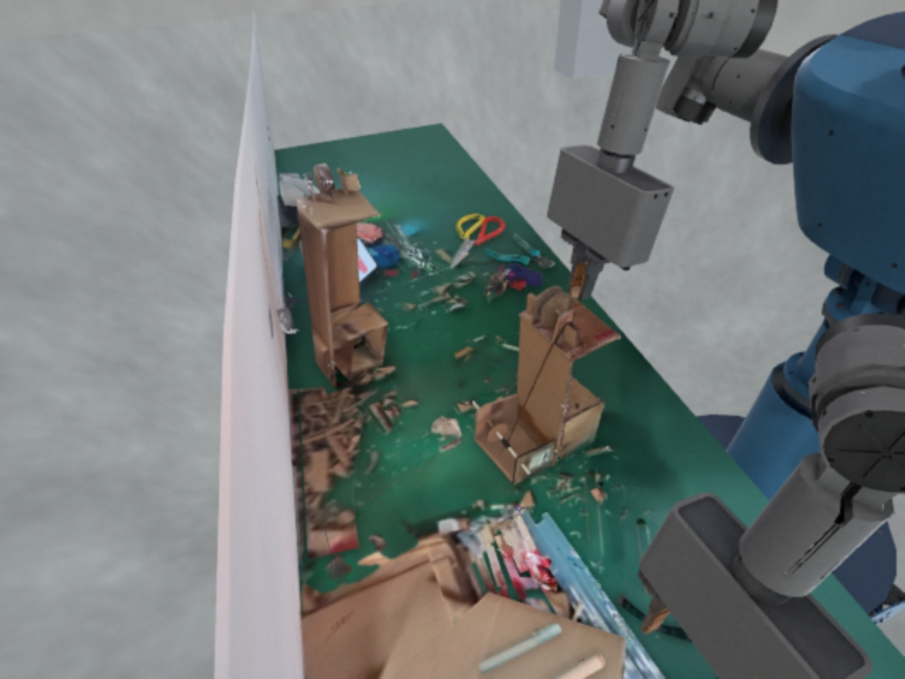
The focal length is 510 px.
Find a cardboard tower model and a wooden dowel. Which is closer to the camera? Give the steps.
Cardboard tower model: at (546, 324), depth ≈ 61.4 cm
Wooden dowel: at (533, 641), depth ≈ 55.1 cm
Compare the depths: 55.1 < 61.4
Answer: wooden dowel
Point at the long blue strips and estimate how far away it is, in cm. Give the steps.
Position in the image: (547, 538)
Edges: (560, 616), (601, 588)
Span in the image = √((601 − 560)² + (616 − 588)²) = 50 px
Actual span ≈ 5.9 cm
Distance = focal length × actual span ÷ span in the image = 510 × 5.9 ÷ 50 = 60.2 cm
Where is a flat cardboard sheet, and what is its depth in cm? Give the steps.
Position in the image: (368, 633)
Edges: (304, 668), (443, 599)
Span in the image = √((443 − 304)² + (668 − 599)²) = 155 px
Actual span ≈ 16.5 cm
Distance = focal length × actual span ÷ span in the image = 510 × 16.5 ÷ 155 = 54.3 cm
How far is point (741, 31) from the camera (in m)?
0.440
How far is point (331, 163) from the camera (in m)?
1.596
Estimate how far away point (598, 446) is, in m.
0.762
